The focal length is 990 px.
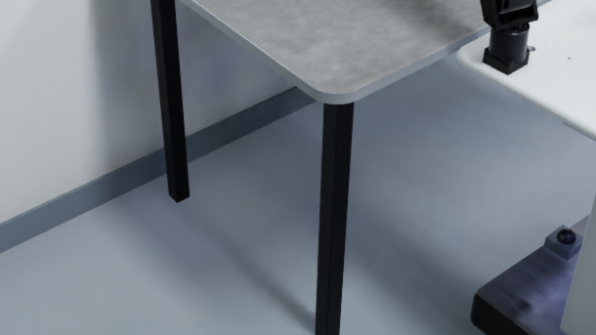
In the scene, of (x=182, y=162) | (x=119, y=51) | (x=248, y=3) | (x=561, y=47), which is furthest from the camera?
(x=182, y=162)

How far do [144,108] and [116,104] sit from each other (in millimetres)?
85

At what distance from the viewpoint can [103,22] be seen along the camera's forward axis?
2.204 metres

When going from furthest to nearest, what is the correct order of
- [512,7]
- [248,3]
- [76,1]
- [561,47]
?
[76,1] → [248,3] → [561,47] → [512,7]

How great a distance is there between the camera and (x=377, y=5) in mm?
1803

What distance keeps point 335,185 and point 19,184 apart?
840 mm

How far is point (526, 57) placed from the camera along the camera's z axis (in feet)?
5.369

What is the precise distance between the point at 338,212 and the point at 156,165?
77.6 centimetres

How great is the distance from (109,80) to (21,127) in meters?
0.232

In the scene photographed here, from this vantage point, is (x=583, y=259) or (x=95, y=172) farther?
(x=95, y=172)

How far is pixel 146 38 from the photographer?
230.9 centimetres

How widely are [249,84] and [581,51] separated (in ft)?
3.682

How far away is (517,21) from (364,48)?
263 mm

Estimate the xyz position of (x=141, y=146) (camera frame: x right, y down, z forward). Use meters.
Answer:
(-0.394, -0.054, 2.484)

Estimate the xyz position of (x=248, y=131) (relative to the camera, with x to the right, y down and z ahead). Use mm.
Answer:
(-135, -99, 2707)

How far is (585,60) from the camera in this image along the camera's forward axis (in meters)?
1.662

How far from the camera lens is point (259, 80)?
2641 millimetres

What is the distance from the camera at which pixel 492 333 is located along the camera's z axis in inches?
82.51

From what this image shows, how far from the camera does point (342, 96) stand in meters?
1.599

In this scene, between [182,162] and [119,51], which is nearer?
[119,51]

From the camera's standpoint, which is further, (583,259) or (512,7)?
(583,259)

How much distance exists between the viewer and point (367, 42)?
67.31 inches

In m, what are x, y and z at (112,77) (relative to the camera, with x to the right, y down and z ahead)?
(-0.432, -0.210, 2.306)
